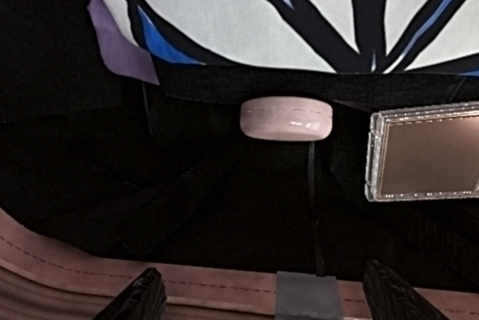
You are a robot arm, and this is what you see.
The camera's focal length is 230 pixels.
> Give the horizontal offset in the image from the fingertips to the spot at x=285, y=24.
7 millimeters right
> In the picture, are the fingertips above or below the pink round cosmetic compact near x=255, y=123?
below
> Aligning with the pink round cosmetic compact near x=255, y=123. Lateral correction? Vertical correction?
5 millimeters left, then 42 millimeters up
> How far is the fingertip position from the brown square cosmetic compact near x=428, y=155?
around 113 millimeters
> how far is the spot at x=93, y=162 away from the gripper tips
around 156 millimeters
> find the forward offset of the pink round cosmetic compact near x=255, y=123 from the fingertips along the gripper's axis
around 57 millimeters
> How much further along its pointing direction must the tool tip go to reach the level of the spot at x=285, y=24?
around 36 millimeters
